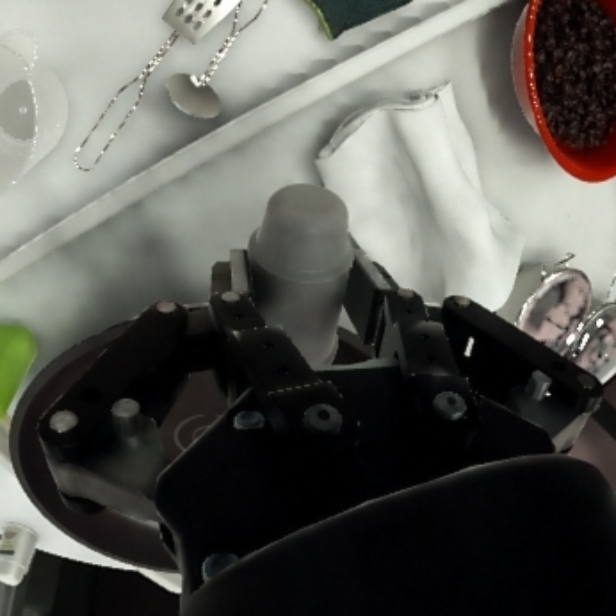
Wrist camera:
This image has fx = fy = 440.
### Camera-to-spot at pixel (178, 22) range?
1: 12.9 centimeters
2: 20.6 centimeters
2

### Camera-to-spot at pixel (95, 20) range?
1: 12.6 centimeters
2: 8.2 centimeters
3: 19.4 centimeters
3

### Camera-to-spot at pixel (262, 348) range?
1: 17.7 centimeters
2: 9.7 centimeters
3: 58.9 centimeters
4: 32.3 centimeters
2

